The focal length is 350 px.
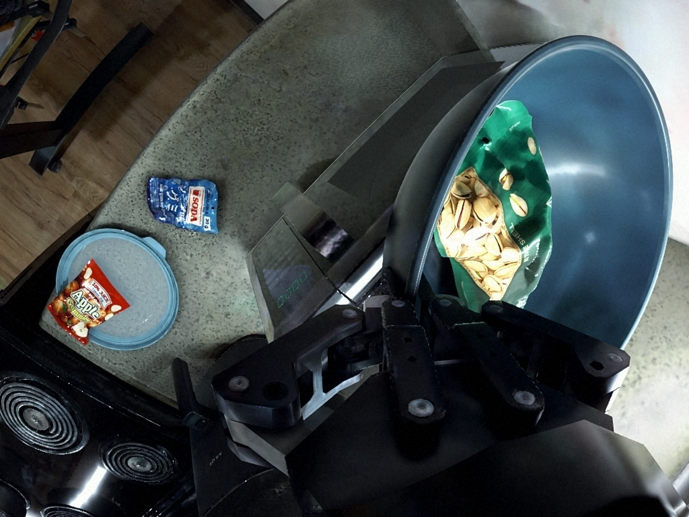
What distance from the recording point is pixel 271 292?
15.00 inches

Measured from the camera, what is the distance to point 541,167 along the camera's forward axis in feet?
0.764

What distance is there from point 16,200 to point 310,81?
54.90 inches

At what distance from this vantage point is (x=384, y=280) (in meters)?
0.161

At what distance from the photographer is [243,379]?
0.084 m

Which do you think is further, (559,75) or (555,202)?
(555,202)

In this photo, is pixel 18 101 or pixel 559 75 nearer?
pixel 559 75

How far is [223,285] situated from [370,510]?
0.563 m

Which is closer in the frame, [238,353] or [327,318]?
[327,318]

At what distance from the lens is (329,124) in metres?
0.530

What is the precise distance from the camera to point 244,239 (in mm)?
551

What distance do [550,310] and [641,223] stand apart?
0.129m

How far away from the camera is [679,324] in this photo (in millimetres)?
340

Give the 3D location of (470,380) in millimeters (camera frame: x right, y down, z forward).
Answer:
(34, 33, 88)

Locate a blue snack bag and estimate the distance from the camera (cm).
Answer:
(192,213), 50.0 cm

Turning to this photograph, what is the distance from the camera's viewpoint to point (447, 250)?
0.213m

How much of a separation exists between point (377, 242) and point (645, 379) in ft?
1.416

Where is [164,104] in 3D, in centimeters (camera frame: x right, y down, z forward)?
(-67.7, -58.0, 112.0)

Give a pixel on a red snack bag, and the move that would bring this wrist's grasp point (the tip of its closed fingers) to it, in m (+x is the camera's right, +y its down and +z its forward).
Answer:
(92, 307), offset (-0.440, 0.068, 0.301)
